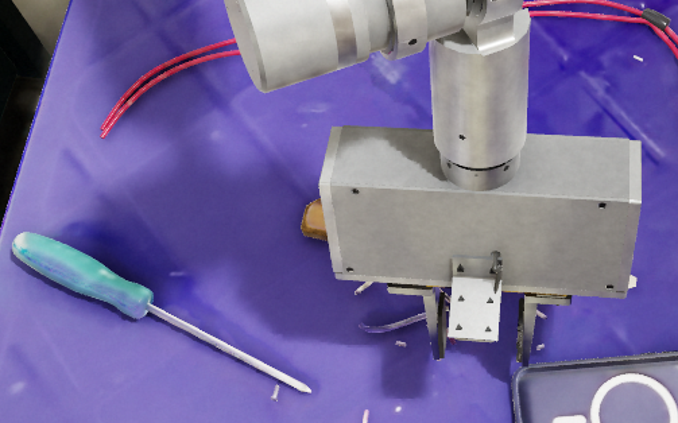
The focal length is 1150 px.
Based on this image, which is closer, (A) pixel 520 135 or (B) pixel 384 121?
(A) pixel 520 135

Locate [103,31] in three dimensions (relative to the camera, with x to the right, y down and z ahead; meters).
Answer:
(-0.188, -0.143, 0.922)

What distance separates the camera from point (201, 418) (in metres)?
0.780

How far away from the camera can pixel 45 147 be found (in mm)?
885

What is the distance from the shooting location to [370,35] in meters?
0.472

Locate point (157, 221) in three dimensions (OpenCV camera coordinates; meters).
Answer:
(-0.133, 0.007, 0.846)

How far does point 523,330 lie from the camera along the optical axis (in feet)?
2.265

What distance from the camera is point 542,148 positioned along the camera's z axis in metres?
0.598

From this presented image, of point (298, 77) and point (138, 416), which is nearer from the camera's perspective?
point (298, 77)

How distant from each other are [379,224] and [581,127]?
27.1 centimetres

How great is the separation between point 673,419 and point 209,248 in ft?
1.118

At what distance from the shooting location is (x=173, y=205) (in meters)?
0.849

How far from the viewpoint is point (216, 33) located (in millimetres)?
906

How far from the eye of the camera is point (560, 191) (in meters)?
0.578

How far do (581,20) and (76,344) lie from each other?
1.447 ft

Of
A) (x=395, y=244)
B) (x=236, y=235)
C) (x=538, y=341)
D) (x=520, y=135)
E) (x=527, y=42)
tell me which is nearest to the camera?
(x=527, y=42)

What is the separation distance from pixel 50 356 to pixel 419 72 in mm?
340
